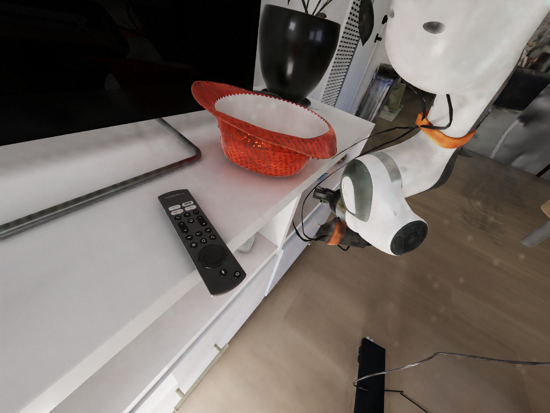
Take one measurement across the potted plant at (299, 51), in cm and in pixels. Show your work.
True size: about 21.6 cm
Endpoints: (258, 51), (335, 51)
Apparent size = 335 - 258 = 77 px
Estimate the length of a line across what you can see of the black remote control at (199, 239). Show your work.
True size: about 3.8 cm
Endpoints: (185, 248), (216, 231)
Apparent size = sqrt((216 - 185)^2 + (248 - 231)^2) = 35 px
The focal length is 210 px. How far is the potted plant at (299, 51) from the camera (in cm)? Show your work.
Distance from the camera = focal length * true size / apparent size = 210 * 21.6 / 77 = 58.9 cm
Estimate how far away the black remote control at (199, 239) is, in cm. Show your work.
Distance from the camera = focal length * true size / apparent size = 210 * 3.8 / 35 = 22.8 cm
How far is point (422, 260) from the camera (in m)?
1.16
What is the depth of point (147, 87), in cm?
33.1
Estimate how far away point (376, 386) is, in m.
0.62
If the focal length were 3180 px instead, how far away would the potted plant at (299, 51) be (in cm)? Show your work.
Distance from the camera = focal length * true size / apparent size = 3180 * 21.6 / 77 = 892.1 cm
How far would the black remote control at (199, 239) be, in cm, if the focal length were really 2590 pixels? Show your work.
Distance from the camera = focal length * true size / apparent size = 2590 * 3.8 / 35 = 281.2 cm
